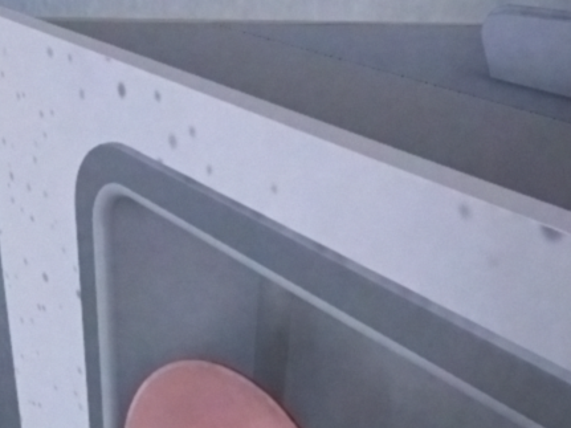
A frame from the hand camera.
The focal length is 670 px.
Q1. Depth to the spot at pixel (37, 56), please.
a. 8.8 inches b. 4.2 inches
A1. a

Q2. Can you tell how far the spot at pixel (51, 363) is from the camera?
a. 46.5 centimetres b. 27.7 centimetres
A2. b

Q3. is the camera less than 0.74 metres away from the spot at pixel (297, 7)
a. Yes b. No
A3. b

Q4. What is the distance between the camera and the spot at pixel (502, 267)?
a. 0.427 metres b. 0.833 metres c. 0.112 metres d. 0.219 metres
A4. c

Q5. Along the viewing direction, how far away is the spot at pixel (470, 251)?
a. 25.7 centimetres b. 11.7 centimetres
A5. b

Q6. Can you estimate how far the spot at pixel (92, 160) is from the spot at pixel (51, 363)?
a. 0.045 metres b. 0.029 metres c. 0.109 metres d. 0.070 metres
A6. c

